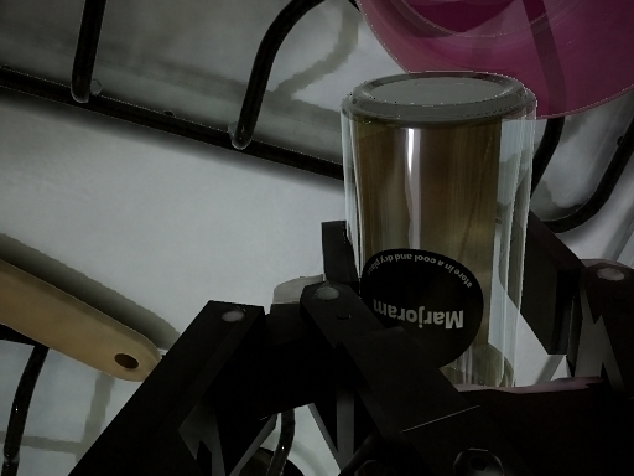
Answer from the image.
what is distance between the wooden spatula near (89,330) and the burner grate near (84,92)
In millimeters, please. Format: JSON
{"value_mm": 106}
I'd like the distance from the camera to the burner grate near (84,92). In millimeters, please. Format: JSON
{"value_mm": 215}
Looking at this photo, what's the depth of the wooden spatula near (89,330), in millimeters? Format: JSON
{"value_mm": 268}
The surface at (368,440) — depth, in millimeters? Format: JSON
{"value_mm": 92}
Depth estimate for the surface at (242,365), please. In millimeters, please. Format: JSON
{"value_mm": 115}
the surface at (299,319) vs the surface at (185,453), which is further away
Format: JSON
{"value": "surface at (299,319)"}
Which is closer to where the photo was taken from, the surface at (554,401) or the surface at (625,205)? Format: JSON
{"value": "surface at (554,401)"}
